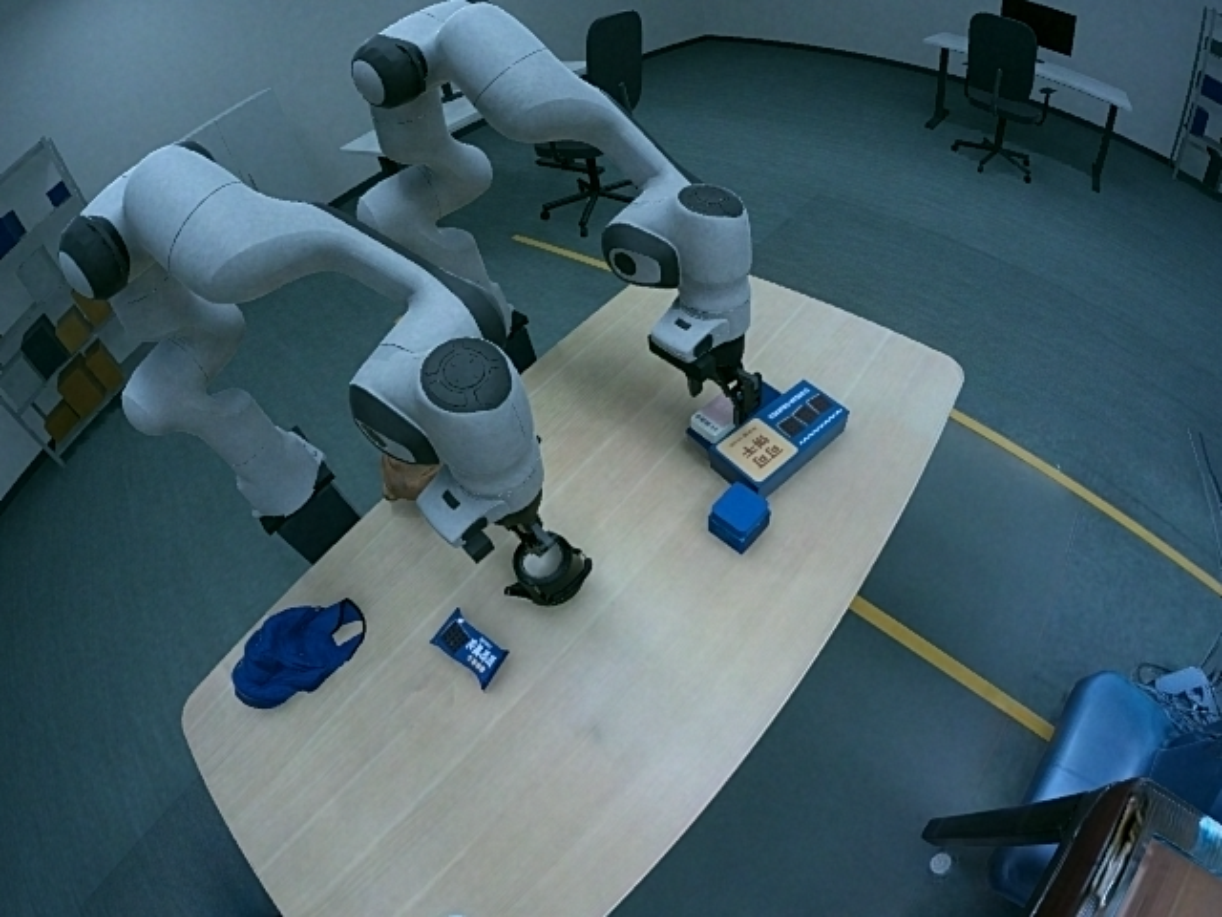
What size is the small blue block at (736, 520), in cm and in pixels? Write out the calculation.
Real size ≈ 7.8 cm
Endpoints: (722, 540), (756, 494)
Size in pixels = √((756 − 722)² + (540 − 494)²) = 57 px
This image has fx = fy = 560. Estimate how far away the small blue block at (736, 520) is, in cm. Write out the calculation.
Depth = focal length × real size / size in pixels = 560 × 7.8 / 57 = 76.6 cm
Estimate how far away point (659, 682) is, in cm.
65.0
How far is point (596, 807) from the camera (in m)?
0.565
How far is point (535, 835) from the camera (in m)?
0.550
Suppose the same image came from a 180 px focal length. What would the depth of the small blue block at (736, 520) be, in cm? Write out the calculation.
Depth = focal length × real size / size in pixels = 180 × 7.8 / 57 = 24.6 cm
